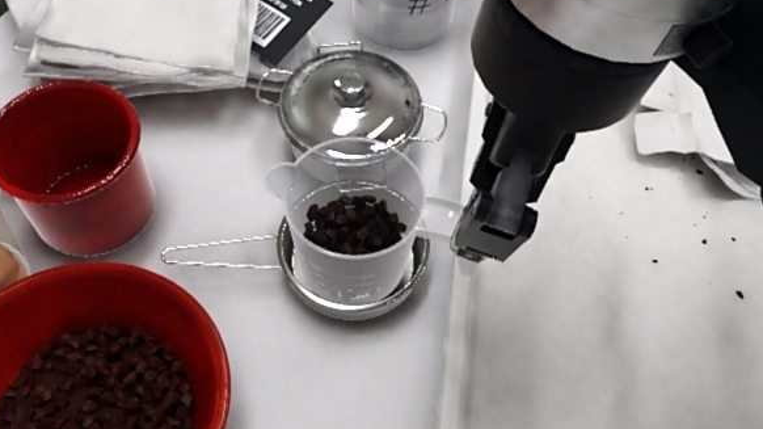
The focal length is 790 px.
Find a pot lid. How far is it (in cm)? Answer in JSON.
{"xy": [384, 89], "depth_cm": 54.0}
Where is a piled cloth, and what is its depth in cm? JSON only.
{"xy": [45, 66], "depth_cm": 53.6}
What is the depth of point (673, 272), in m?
0.533
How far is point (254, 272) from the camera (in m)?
0.523
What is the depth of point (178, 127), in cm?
58.1
